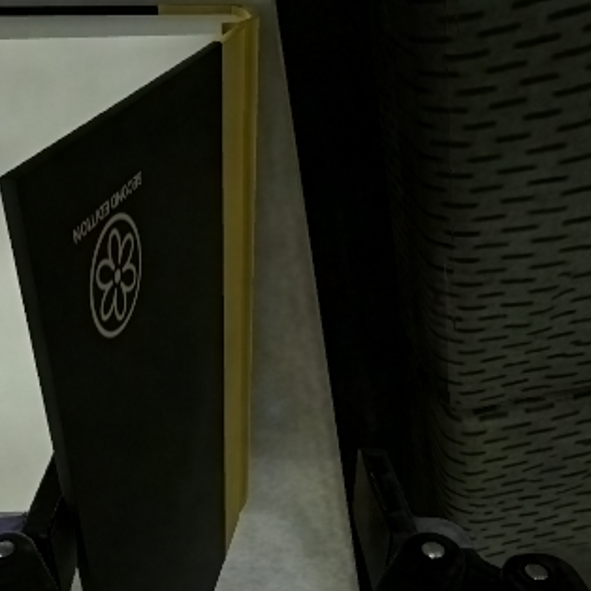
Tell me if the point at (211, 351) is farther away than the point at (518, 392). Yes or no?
no

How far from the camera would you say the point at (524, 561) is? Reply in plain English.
The distance from the camera to the point at (524, 561) is 133 millimeters.

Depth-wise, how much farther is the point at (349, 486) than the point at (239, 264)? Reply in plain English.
The camera's distance to the point at (349, 486) is greater than its distance to the point at (239, 264) by 768 millimeters.

